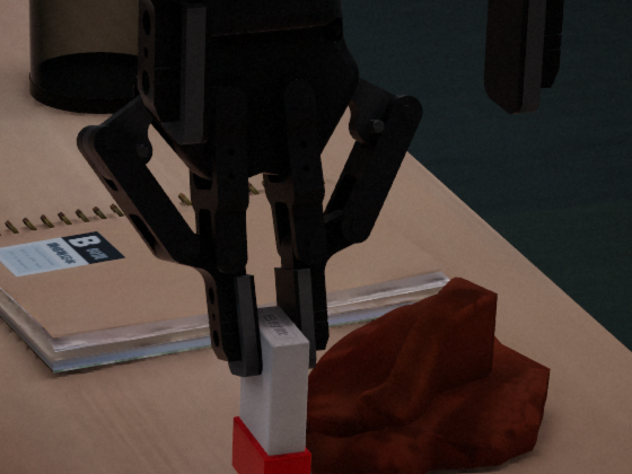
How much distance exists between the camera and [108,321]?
1.372 m

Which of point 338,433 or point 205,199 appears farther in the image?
point 338,433

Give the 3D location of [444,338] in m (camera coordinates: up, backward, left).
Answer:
(-0.043, -1.277, -0.054)

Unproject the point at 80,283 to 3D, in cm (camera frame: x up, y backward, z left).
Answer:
(-2.2, -142.7, 11.1)

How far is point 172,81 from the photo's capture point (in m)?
0.761

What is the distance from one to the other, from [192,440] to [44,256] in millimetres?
198

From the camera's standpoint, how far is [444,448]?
126.9cm

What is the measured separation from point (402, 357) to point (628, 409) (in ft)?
0.408

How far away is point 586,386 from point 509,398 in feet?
0.255

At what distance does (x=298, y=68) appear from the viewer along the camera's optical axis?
43.76 inches

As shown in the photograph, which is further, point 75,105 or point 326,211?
point 75,105

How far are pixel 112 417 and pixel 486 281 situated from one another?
23.5 cm

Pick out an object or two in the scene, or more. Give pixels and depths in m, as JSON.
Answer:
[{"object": "brown cloth", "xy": [482, 407], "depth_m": 1.282}, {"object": "brown spiral notebook", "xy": [111, 315], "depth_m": 1.381}, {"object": "small stamp", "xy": [275, 421], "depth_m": 1.111}]

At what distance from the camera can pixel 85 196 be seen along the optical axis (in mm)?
1553

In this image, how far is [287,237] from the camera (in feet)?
3.701

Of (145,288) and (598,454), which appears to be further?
(145,288)

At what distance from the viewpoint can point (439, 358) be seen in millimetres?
1278

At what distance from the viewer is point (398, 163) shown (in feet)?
3.692
